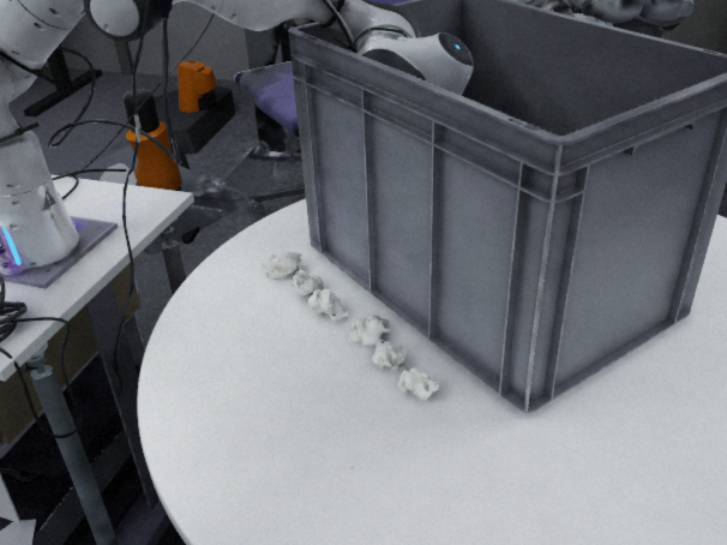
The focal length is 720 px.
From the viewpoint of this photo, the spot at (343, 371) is 112 centimetres away.
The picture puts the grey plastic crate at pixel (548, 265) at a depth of 90 centimetres.
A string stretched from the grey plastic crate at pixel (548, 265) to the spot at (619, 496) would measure 31 centimetres.
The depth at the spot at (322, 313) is 124 centimetres.
